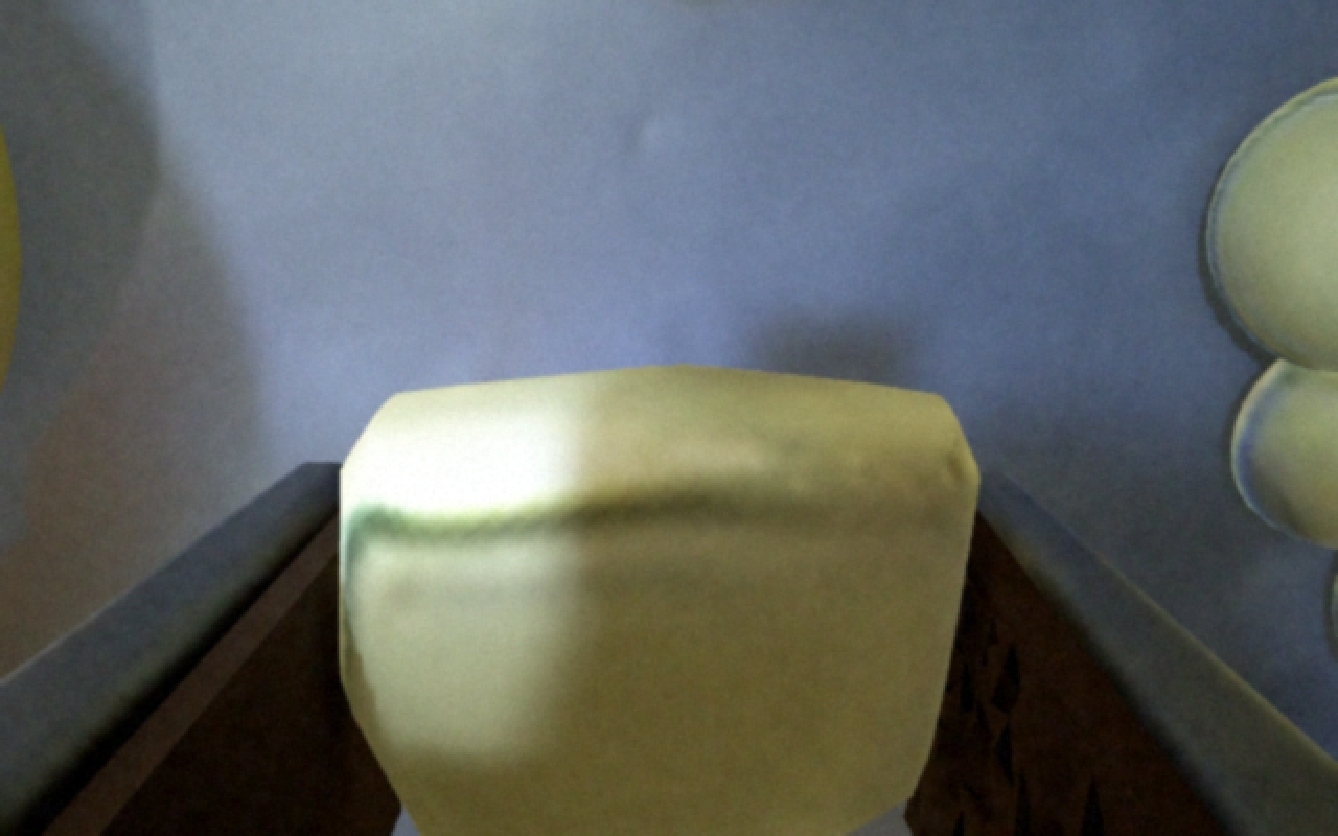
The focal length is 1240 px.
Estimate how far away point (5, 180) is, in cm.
20.6
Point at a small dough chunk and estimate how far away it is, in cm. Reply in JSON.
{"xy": [504, 544], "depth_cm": 6.3}
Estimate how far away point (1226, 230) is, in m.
0.211
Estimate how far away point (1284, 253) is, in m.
0.202
